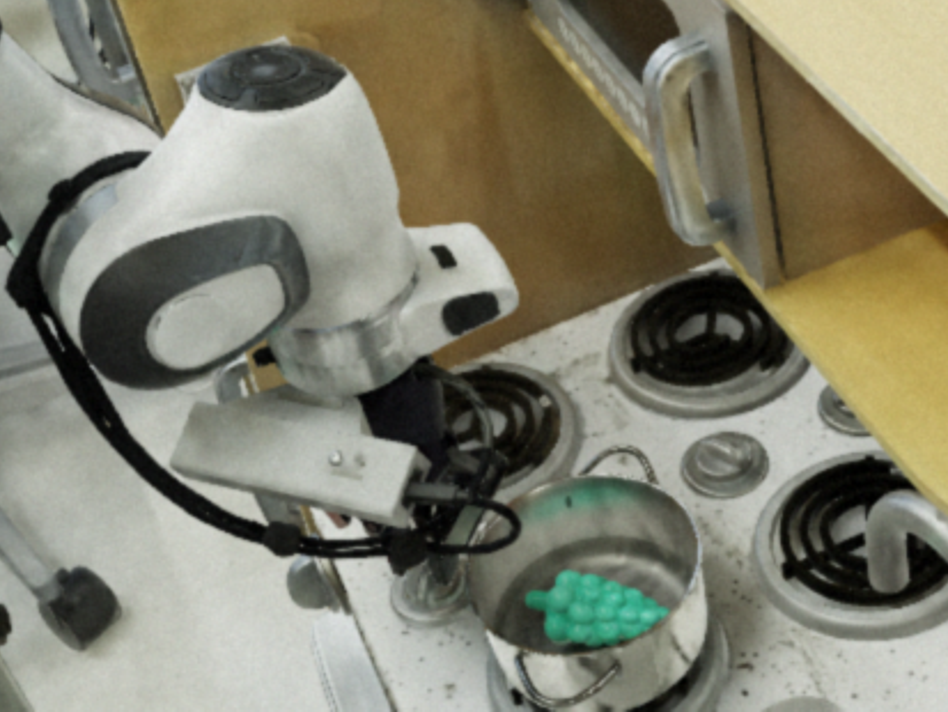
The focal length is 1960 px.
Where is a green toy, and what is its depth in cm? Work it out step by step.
Position in the image: (586, 618)
Edge pixels: (595, 647), (599, 576)
Size in the image = √((599 - 595)² + (647 - 576)²) = 71 px
Real size ≈ 3.8 cm
Depth = focal length × real size / size in the image = 1960 × 3.8 / 71 = 104.9 cm
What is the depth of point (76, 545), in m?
2.058
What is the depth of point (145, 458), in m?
0.956
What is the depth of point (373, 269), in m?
0.972
